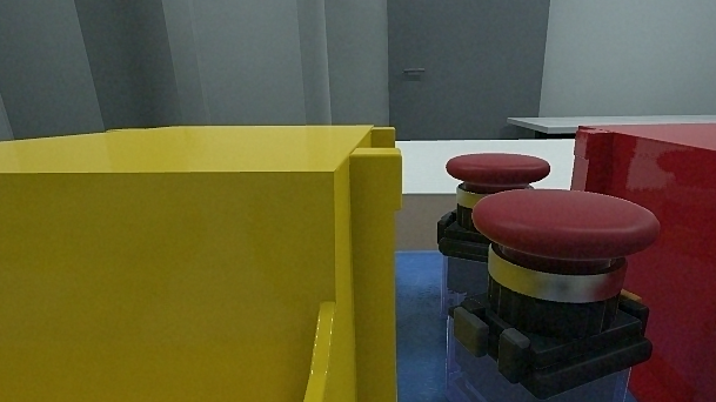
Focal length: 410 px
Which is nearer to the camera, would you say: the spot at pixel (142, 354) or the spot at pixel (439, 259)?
spot at pixel (142, 354)

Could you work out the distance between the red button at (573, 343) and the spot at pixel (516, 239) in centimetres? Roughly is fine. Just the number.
3

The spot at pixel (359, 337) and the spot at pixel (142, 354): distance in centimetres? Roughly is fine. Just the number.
4

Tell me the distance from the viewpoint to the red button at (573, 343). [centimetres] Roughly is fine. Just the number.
8

